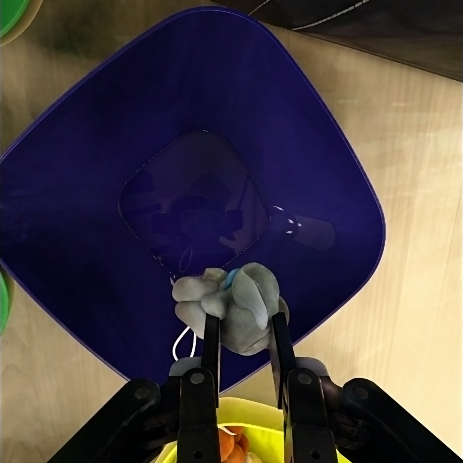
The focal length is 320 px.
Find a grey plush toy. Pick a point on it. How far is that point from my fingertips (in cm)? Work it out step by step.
Where the fingertips would meet: at (245, 328), depth ≈ 16.3 cm
Grey plush toy: at (239, 308), depth ≈ 15.3 cm
Forward = object depth − fingertip depth = 15.3 − 16.3 = -1.0 cm
Right of the fingertips ≈ -0.3 cm
Down from the fingertips ≈ -1.2 cm
Total distance = √(forward² + right² + down²) = √((-1.0)² + (-0.3)² + (-1.2)²) = 1.6 cm
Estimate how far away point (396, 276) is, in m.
0.31
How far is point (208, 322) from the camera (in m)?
0.15
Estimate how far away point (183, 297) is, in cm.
16.2
